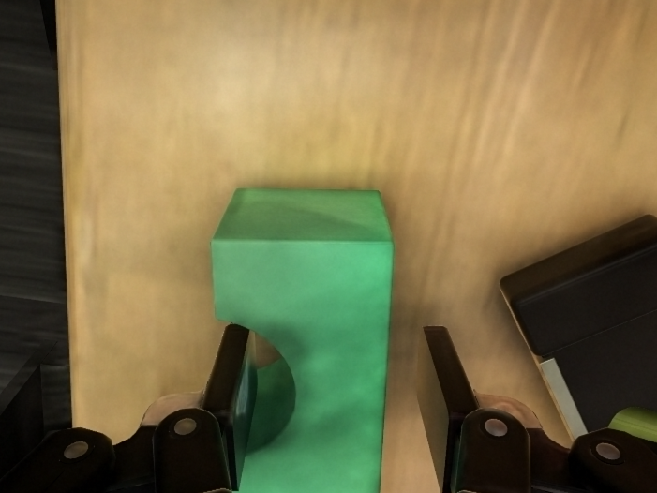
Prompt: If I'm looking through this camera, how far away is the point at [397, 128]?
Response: 14.9 centimeters

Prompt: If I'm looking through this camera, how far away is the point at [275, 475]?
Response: 14.4 centimeters

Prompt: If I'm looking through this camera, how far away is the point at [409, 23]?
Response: 13.9 centimeters

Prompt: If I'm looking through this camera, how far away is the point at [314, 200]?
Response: 14.6 centimeters

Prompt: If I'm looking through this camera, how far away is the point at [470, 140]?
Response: 15.0 centimeters

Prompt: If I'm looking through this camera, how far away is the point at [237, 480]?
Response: 12.7 centimeters

